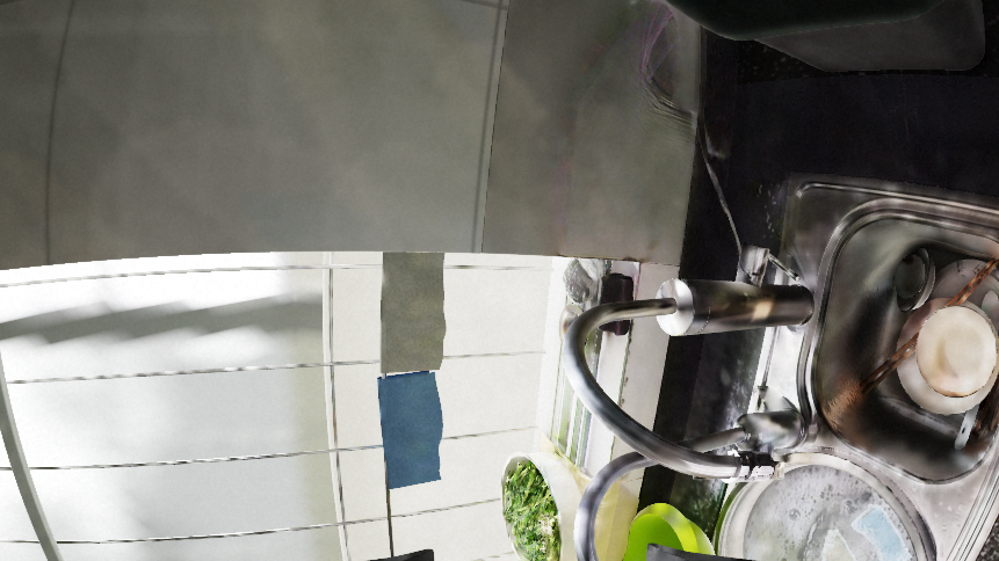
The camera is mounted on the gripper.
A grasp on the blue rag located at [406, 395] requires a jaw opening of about 3 in.
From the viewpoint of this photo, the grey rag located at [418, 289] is 24 in away.
